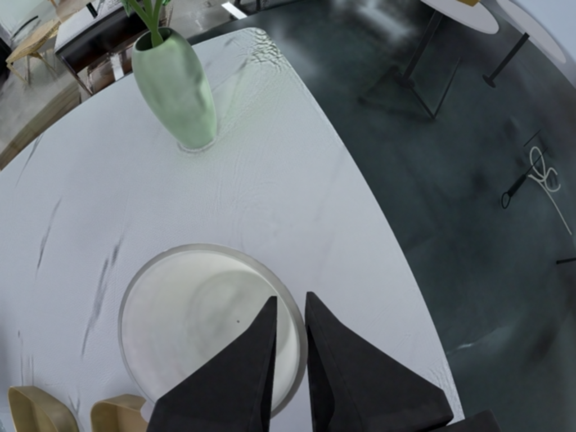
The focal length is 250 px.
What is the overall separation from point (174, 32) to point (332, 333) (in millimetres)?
193

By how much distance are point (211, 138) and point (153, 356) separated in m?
0.203

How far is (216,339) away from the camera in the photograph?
0.163 m

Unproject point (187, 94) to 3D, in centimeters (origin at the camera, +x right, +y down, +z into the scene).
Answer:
(-7.5, -9.1, 16.5)

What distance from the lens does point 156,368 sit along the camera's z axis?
0.102 meters

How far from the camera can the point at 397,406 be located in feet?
0.110

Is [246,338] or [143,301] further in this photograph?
[143,301]

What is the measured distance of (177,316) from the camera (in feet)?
0.486

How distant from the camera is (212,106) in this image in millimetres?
206

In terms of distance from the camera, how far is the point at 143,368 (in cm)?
9.3

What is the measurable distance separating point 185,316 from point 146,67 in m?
0.174

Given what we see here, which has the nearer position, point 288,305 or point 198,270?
point 288,305

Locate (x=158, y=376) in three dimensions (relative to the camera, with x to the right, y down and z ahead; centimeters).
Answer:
(-6.5, 8.0, 9.8)

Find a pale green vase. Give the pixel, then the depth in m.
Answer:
[188,118], 0.188 m

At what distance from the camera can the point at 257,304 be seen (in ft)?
0.561

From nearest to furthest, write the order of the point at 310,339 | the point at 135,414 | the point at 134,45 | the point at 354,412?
the point at 354,412 → the point at 310,339 → the point at 134,45 → the point at 135,414

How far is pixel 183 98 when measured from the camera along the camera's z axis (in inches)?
6.50
